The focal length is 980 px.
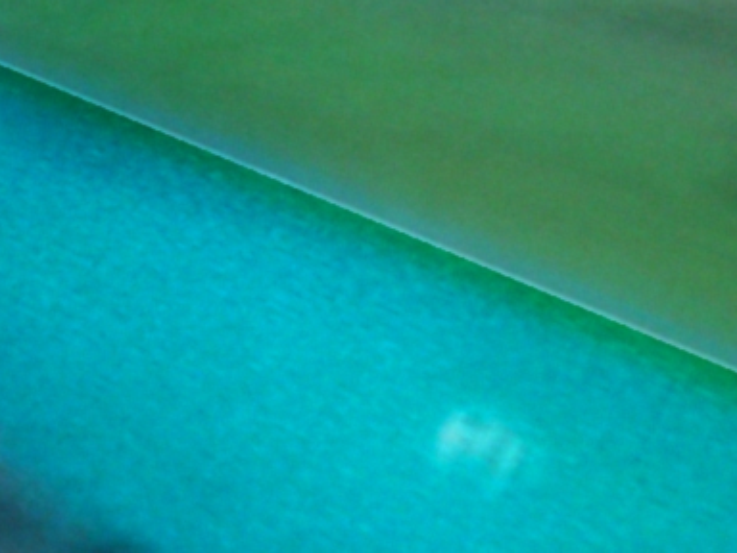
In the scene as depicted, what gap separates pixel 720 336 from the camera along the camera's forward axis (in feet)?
0.834

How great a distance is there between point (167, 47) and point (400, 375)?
0.148 metres

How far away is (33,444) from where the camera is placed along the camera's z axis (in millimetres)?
255

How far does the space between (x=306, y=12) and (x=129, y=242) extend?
104 mm

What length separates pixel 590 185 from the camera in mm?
283

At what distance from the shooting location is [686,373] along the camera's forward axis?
250 mm

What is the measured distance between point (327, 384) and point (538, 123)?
4.12 inches

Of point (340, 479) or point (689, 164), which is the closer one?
point (340, 479)

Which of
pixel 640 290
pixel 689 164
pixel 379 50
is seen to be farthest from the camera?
pixel 379 50

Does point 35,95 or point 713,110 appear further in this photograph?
point 35,95

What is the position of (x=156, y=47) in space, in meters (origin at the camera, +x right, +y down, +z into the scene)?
(-0.072, -0.078, 0.329)

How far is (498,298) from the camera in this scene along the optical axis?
0.872 feet

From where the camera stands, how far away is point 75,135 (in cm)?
31.1

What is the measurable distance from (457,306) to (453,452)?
4.2 centimetres

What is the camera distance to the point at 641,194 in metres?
0.279

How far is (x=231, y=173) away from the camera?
0.975 feet

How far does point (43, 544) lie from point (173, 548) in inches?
1.33

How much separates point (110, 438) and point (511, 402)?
105 millimetres

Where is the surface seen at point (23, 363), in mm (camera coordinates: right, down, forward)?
(-96, 24, 268)

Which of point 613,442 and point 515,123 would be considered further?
point 515,123

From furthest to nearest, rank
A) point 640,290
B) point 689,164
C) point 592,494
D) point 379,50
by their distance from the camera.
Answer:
point 379,50 → point 689,164 → point 640,290 → point 592,494

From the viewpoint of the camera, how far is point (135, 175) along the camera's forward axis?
0.985ft

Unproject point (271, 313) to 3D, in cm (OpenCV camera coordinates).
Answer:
(-2.7, 1.0, 26.9)
